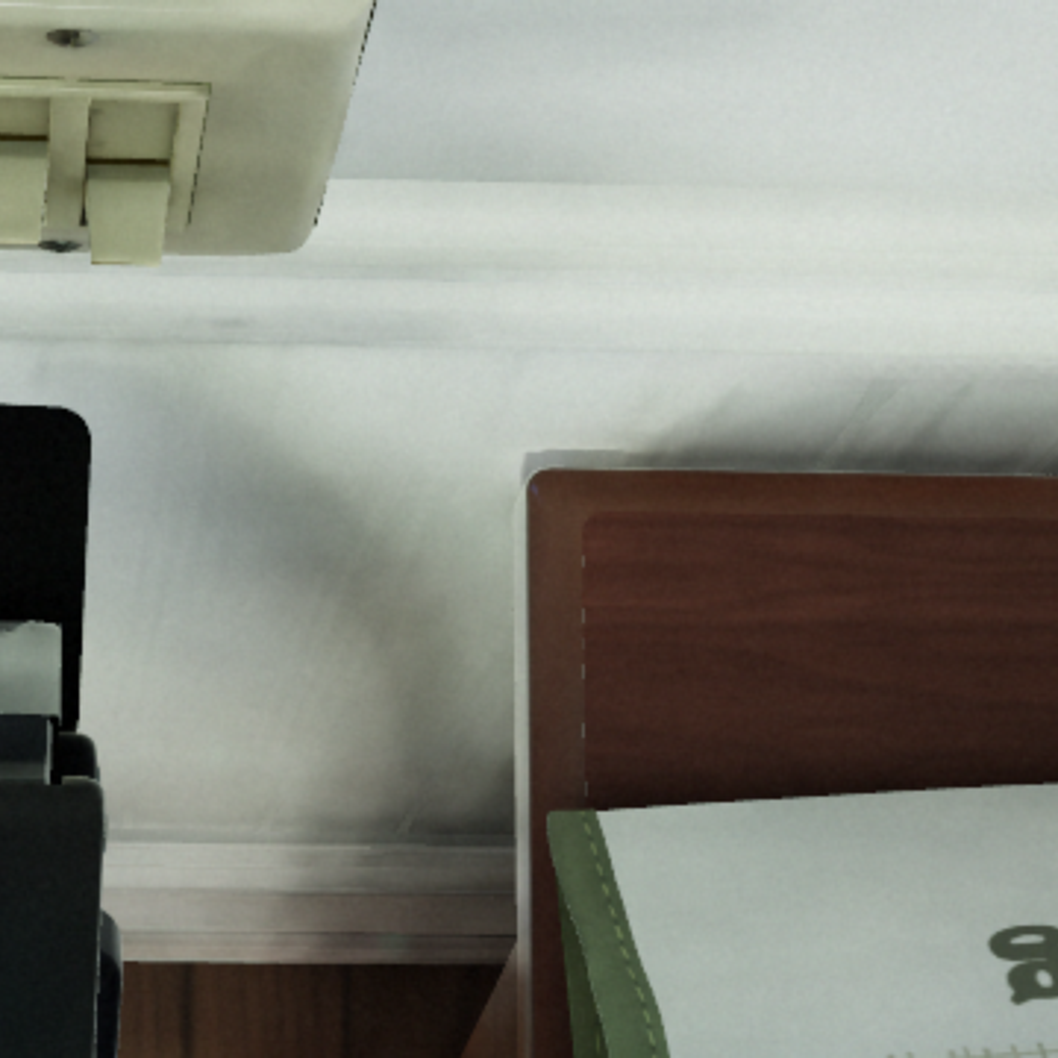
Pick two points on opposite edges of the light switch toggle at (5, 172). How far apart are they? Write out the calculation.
True size ≈ 1.4 cm
Opposite edges: (5, 132), (5, 243)
Size in the image = 243 - 132 = 111 px
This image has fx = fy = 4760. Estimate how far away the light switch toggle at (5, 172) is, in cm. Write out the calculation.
Depth = focal length · true size / size in the image = 4760 · 1.4 / 111 = 60.0 cm
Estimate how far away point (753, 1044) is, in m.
0.877
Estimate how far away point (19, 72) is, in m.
0.570
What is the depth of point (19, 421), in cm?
54.8
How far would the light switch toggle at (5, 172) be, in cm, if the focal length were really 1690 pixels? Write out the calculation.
Depth = focal length · true size / size in the image = 1690 · 1.4 / 111 = 21.3 cm
